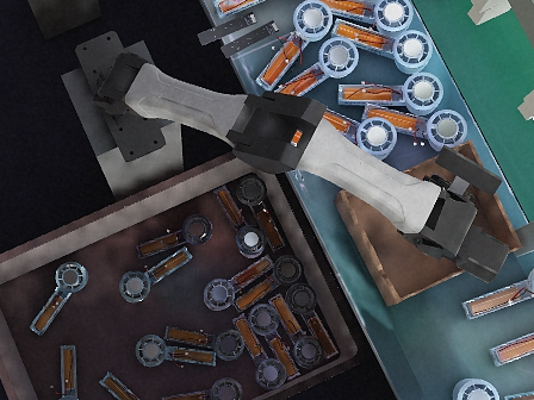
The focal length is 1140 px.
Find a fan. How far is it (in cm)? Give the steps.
Location: (67, 273)
Endpoints: (32, 322), (81, 265)
Size in pixels = √((81 − 32)² + (322 − 265)²) = 75 px
True size ≈ 14.6 cm
Depth = focal length × true size / size in pixels = 1140 × 14.6 / 75 = 221.9 cm
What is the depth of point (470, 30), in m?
1.788
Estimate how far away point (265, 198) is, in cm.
226.2
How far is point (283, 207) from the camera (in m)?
2.115
